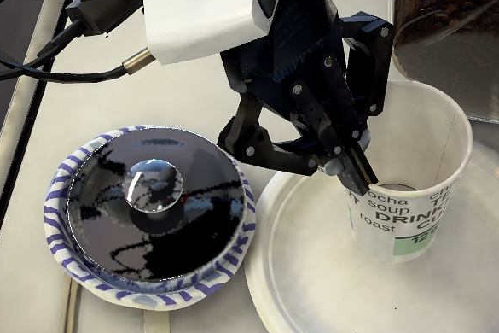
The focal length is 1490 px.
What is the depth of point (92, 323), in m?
1.065
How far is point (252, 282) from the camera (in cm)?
105.3
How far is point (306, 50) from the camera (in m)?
0.866
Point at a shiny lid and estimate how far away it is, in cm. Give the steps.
Location: (186, 199)
Opposite edges: (66, 222), (245, 197)
Size in pixels = √((245 - 66)² + (222 - 197)²) = 181 px
Real size ≈ 12.8 cm
Distance from the camera = focal length × real size / size in pixels = 1490 × 12.8 / 181 = 105.4 cm
